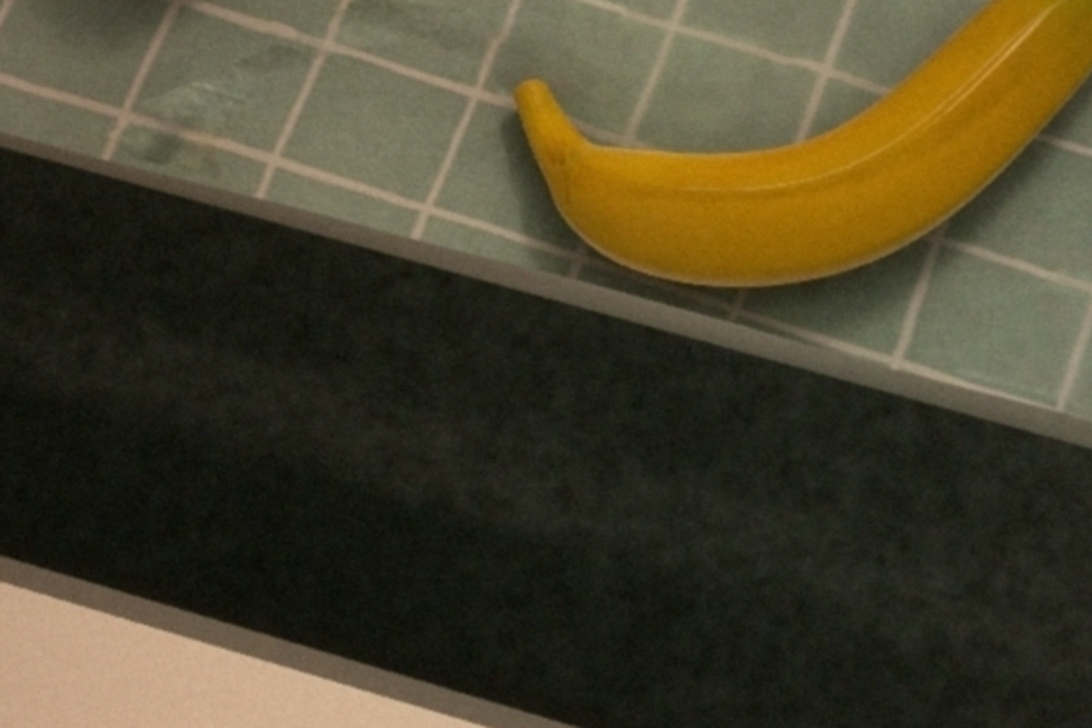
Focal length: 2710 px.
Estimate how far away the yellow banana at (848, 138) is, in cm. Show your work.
Actual size ≈ 14.9 cm
Endpoints: (558, 205), (1080, 86)
Size in pixels = √((1080 - 558)² + (205 - 86)²) = 535 px
Distance from the camera = focal length × actual size / size in pixels = 2710 × 14.9 / 535 = 75.5 cm
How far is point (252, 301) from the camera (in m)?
1.57
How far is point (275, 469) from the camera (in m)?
1.54
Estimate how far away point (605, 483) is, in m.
1.53
